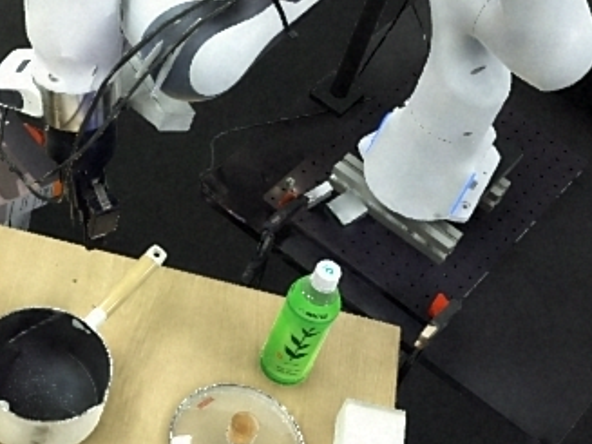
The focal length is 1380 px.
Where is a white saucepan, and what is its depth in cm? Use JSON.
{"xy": [42, 370], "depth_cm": 170.0}
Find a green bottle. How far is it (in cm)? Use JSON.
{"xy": [285, 341], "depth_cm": 168.6}
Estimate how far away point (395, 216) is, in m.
1.940
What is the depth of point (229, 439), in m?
1.661
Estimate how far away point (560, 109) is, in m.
2.191
